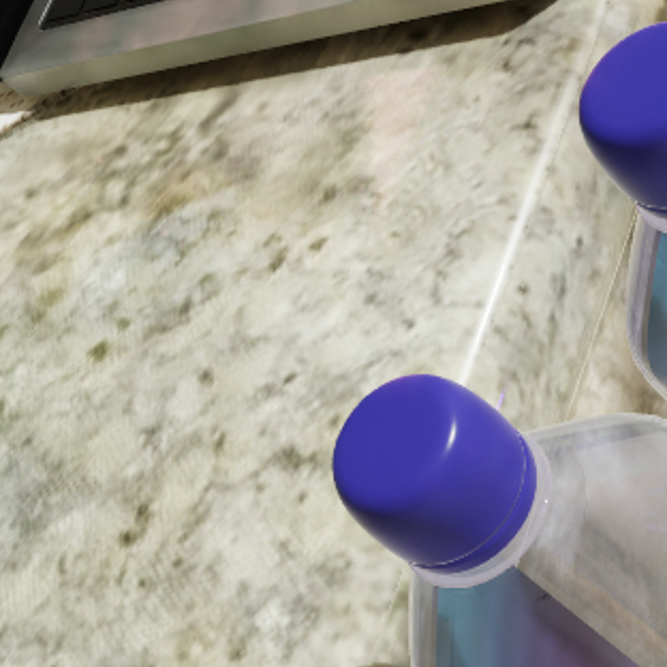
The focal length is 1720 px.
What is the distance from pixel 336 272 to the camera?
42.5 cm

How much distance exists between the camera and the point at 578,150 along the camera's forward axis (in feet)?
1.345

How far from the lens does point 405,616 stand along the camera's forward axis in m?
0.367

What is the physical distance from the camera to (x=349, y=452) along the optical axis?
297mm

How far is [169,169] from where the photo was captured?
1.624ft

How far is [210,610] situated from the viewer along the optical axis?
39.1 cm

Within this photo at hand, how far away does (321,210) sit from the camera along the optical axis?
1.450 feet

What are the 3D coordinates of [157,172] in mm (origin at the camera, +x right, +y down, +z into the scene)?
(-51, -47, 499)

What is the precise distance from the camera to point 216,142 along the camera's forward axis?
48.8cm

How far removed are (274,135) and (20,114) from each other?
0.414ft

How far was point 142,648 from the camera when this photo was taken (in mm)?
397

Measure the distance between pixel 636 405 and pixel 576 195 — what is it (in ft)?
0.209

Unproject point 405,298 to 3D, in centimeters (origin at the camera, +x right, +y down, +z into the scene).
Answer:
(1.7, -0.8, 40.5)

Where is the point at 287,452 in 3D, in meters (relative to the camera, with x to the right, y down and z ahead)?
(-0.011, 0.028, 0.402)

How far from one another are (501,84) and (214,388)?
10.3 cm
